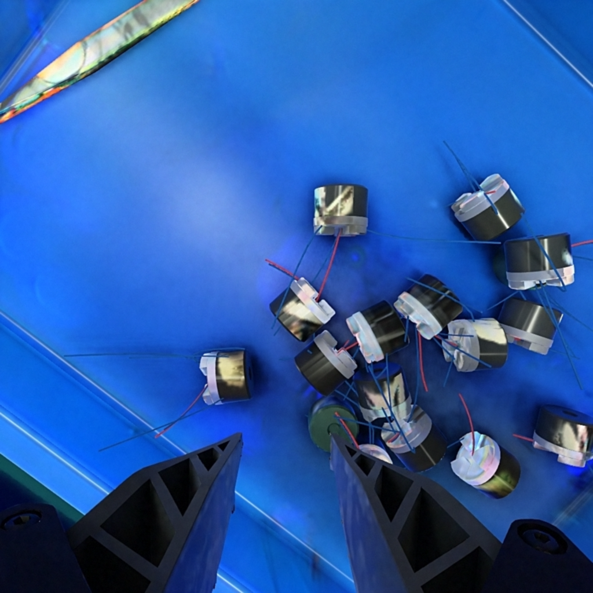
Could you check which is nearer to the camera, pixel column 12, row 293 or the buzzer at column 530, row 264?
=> the buzzer at column 530, row 264
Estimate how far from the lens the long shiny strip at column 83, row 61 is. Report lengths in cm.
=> 13.9 cm
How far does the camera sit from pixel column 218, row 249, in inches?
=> 5.9 in
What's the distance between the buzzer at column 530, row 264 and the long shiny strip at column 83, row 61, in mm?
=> 172 mm
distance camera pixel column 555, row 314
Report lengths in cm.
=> 13.7 cm
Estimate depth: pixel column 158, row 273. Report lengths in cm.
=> 15.1 cm
